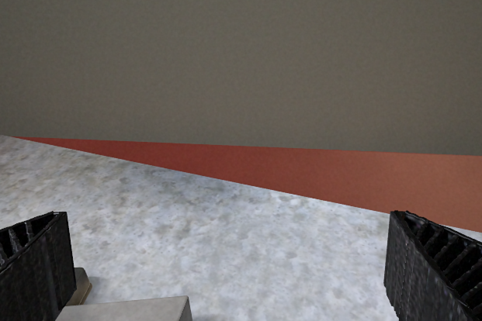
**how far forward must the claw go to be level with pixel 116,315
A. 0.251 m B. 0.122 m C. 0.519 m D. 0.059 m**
B

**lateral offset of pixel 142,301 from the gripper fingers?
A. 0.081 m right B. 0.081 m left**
B

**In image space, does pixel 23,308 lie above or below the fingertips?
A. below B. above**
A

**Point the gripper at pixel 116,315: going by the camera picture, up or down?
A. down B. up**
A

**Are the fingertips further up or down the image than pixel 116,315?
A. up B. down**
A

